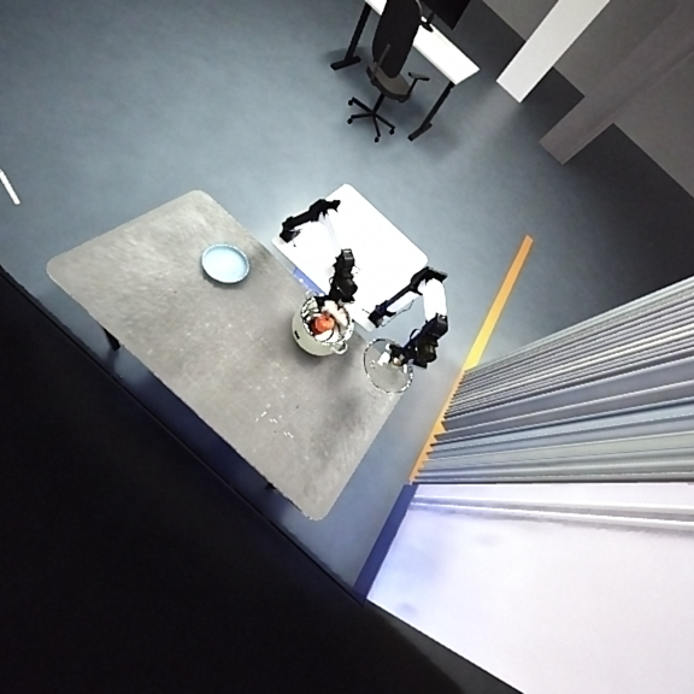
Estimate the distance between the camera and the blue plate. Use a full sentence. The distance between the camera and the blue plate comes out to 1.40 m.
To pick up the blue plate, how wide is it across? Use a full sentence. For the blue plate, the width is 0.20 m.
